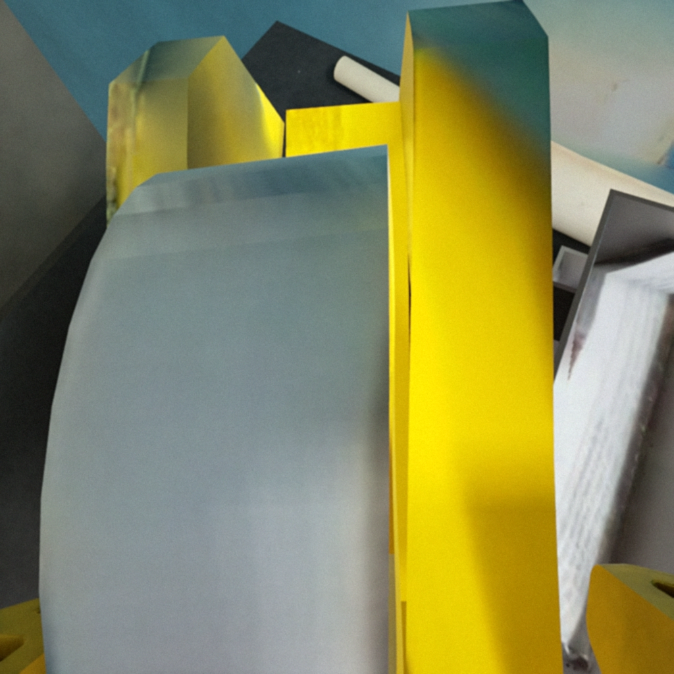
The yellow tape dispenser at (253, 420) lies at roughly 0.037m from the camera.
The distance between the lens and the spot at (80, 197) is 1.635m.
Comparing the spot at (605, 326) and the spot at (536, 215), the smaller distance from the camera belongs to the spot at (536, 215).
